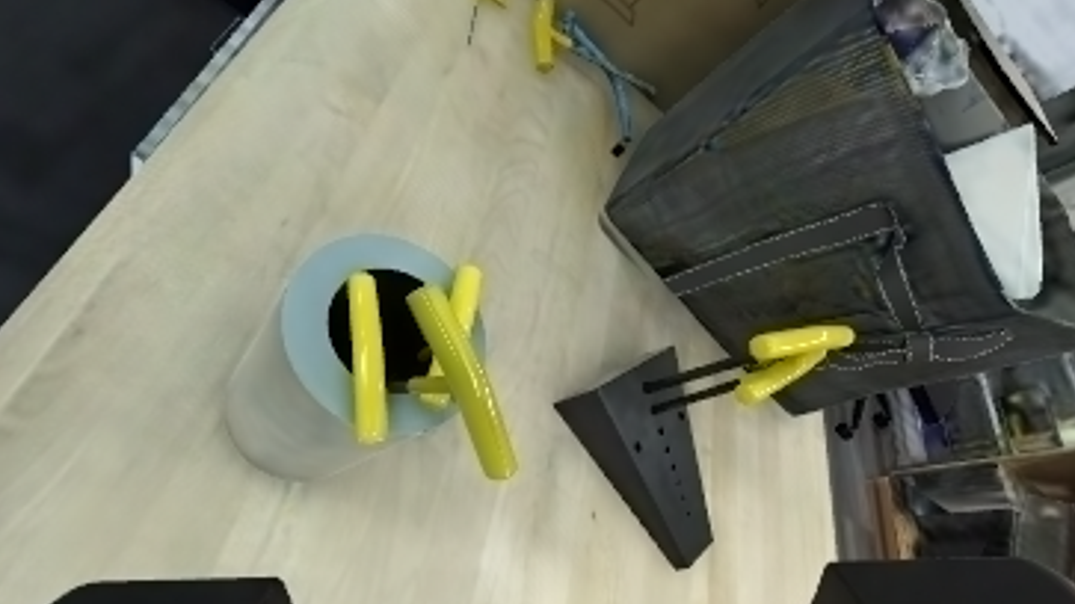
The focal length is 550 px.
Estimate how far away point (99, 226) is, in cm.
34.2
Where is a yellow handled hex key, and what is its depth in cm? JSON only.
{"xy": [371, 353], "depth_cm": 23.5}
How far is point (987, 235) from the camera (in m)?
0.443
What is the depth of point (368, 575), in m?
0.361
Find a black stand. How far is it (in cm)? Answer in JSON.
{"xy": [650, 445], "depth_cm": 50.7}
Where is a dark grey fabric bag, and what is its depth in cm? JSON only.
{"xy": [762, 229], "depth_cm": 54.5}
